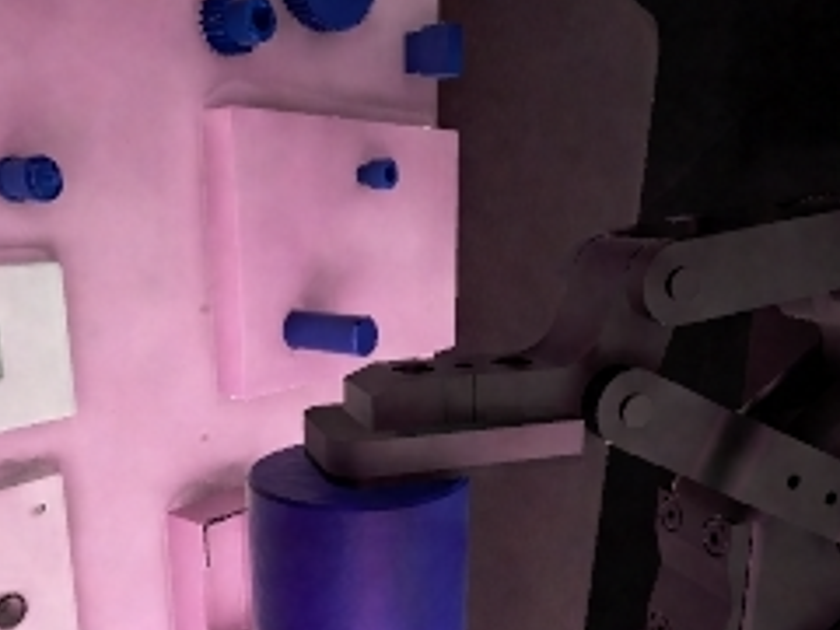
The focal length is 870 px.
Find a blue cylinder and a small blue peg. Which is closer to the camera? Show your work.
Blue cylinder: pixel (358, 337), depth ≈ 31.9 cm
Small blue peg: pixel (43, 173), depth ≈ 24.3 cm
Comparison: 24.3 < 31.9
Answer: small blue peg
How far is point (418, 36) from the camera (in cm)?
38.7
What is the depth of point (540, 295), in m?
0.559
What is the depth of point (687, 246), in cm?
12.3
